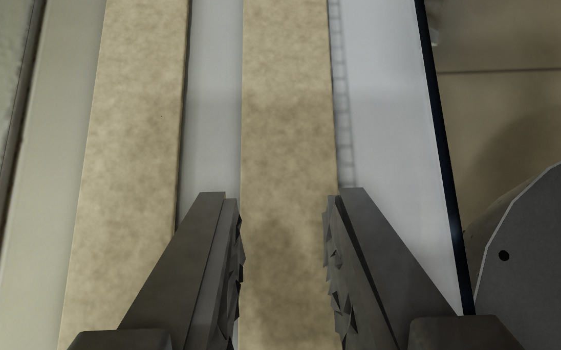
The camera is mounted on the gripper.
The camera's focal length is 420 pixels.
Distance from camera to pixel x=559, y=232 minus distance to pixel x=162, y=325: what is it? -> 45.1 cm
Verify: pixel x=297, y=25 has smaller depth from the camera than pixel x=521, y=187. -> yes
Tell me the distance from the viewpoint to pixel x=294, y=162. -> 10.5 cm
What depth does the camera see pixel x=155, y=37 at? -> 11.9 cm
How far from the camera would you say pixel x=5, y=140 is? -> 11.4 cm
